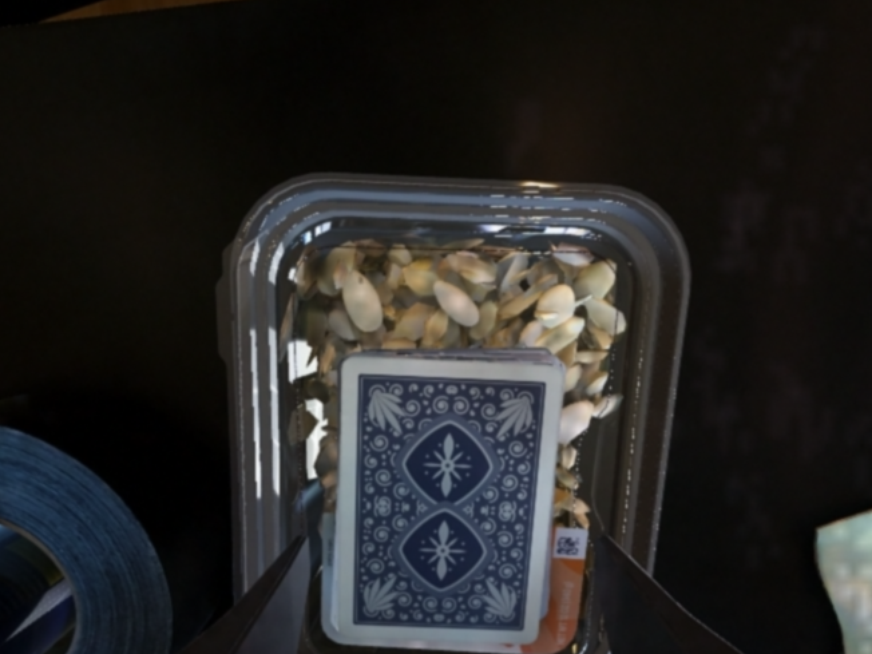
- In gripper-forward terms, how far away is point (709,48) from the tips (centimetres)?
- Approx. 10.1 centimetres.
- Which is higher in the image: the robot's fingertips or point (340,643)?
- In the image, the robot's fingertips appear higher than point (340,643).
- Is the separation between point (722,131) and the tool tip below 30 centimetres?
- yes
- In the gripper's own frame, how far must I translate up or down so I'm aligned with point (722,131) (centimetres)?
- For the arm to point straight at point (722,131), its up/down shift in the tool frame is 13.9 centimetres up.
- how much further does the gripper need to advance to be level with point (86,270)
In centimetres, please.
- 9.8 centimetres in the pointing direction.
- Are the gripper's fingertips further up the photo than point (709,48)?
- No.
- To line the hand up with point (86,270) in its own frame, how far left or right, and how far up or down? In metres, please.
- Move the gripper 0.166 metres left and 0.079 metres up.
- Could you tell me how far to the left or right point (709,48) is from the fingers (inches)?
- Around 4.5 inches right.
